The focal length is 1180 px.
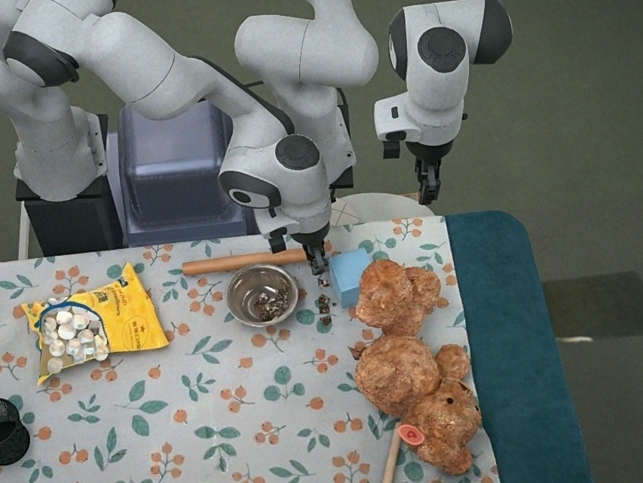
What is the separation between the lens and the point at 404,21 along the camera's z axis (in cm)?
173.1

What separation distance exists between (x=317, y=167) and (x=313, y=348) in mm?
410

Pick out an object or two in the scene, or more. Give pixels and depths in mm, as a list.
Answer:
- thin wooden stick [396, 436]: 2044 mm
- orange-brown plush animal [428, 383]: 1998 mm
- black mesh pen holder [8, 438]: 1962 mm
- metal bowl [243, 295]: 2207 mm

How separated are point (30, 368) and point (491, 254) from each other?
2.909 feet

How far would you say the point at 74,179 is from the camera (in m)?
2.307

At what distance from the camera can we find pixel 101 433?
2067mm

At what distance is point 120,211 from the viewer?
2.751 m

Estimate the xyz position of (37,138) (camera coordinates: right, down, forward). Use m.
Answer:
(-0.527, -0.191, 2.185)

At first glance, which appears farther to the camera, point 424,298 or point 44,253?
point 44,253

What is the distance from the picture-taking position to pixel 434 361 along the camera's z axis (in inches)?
80.06

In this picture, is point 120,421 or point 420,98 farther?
point 120,421

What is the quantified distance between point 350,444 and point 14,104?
839 mm

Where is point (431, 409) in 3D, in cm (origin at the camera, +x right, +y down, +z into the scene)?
(18.3, 27.8, 195.7)

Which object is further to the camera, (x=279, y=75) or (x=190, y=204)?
(x=190, y=204)

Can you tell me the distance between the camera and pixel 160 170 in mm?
2347

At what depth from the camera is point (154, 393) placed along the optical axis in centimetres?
210.7

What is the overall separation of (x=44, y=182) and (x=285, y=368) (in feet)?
2.004

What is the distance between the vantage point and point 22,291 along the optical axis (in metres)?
2.224
